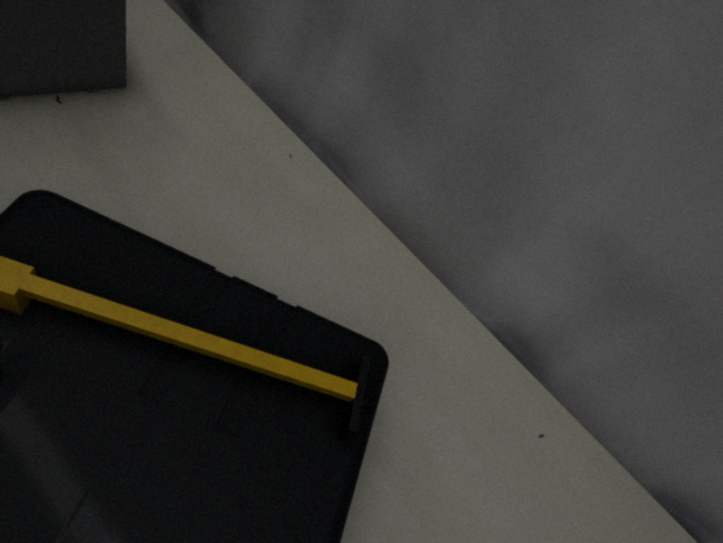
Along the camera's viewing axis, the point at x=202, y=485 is 211 mm out.
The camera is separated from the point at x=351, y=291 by 363 mm.
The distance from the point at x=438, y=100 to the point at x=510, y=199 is 79 mm.
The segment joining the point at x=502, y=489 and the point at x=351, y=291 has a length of 165 mm.
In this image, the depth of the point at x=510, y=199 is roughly 324 mm.
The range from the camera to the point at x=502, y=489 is 325 mm.
